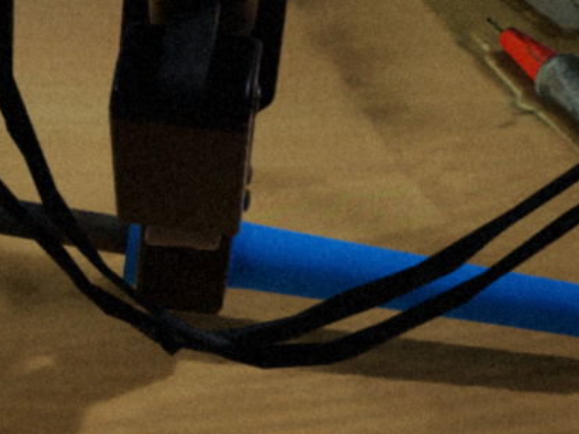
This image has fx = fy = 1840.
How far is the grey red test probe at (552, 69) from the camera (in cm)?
52.6
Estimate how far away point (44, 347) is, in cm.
45.4
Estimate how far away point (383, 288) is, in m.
0.324
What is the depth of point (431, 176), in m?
0.519
